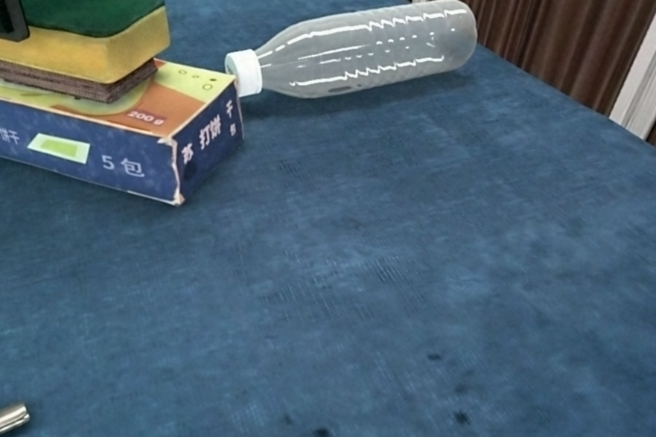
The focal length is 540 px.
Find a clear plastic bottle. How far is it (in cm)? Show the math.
Location: (369, 50)
Edge pixels: (359, 11), (374, 86)
Span in pixels = √((374 − 359)² + (86 − 11)²) = 76 px
Real span ≈ 6.2 cm
Depth = focal length × real span ÷ span in pixels = 540 × 6.2 ÷ 76 = 44.1 cm
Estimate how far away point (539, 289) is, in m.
0.303
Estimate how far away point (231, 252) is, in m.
0.314
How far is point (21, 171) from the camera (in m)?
0.365
